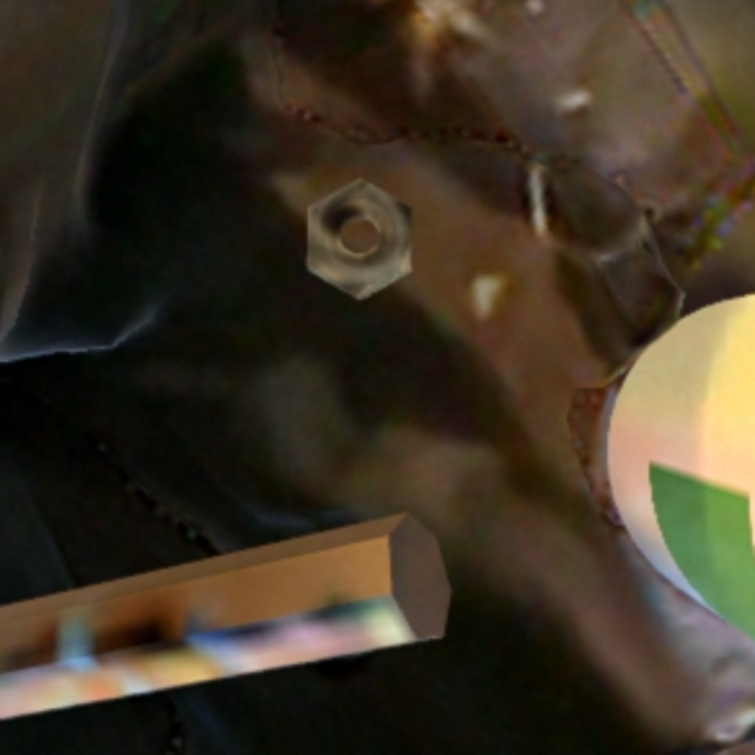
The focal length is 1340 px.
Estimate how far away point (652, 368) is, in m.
0.243
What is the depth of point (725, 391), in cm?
18.4
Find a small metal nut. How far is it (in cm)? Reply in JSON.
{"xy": [360, 275], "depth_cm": 25.5}
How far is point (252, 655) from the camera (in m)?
0.051
